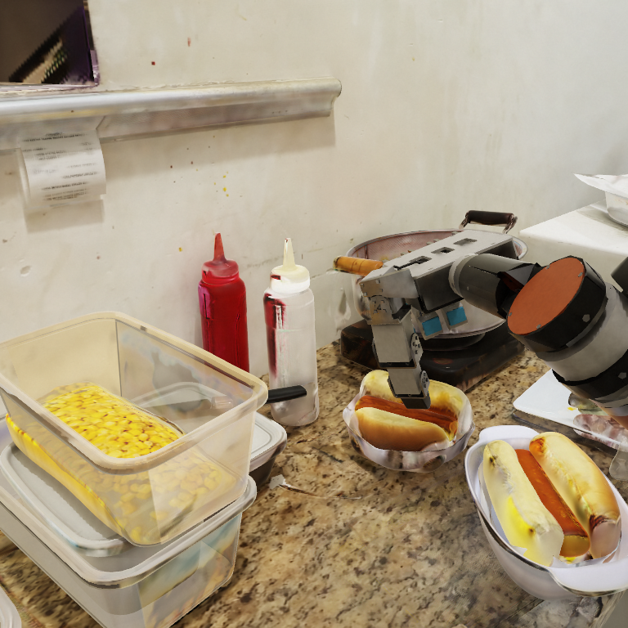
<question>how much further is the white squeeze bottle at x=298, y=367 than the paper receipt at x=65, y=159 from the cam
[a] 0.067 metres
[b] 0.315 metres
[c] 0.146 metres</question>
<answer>c</answer>
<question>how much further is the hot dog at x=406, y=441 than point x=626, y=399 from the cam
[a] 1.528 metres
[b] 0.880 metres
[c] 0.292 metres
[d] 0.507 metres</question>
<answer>c</answer>
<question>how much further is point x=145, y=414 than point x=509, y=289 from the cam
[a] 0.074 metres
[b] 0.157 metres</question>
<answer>b</answer>
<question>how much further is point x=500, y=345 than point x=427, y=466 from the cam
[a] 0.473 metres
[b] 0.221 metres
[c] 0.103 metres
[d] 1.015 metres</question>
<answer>b</answer>
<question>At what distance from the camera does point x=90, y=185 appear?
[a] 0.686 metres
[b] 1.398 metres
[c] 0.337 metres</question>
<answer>a</answer>
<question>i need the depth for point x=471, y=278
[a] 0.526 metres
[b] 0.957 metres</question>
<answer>a</answer>
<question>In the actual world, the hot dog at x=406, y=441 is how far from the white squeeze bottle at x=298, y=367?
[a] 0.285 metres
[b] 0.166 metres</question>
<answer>b</answer>
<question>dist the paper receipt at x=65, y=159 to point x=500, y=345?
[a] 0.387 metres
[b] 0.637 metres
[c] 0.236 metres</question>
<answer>b</answer>
